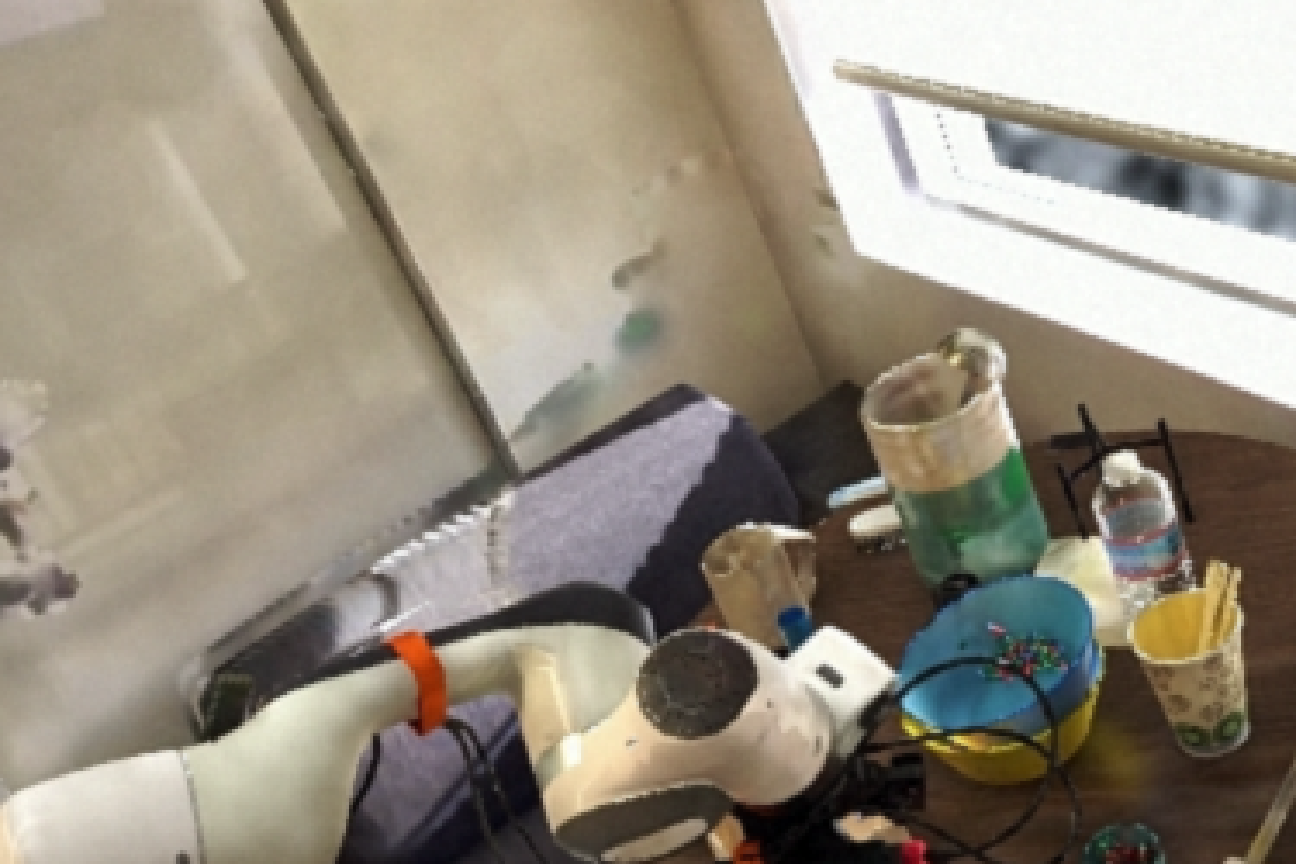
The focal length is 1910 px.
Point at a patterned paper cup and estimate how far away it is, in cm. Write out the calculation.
Location: (1169, 637)
Endpoints: (1181, 591), (1193, 756)
Apparent size = sqrt((1193 - 1181)**2 + (756 - 591)**2) = 165 px
Real size ~ 13.2 cm
Distance from the camera = focal length * real size / apparent size = 1910 * 13.2 / 165 = 152.8 cm
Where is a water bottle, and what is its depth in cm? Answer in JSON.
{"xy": [1121, 520], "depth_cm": 154.2}
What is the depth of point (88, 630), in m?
2.920
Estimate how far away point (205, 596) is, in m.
2.995
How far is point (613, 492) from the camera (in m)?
2.906
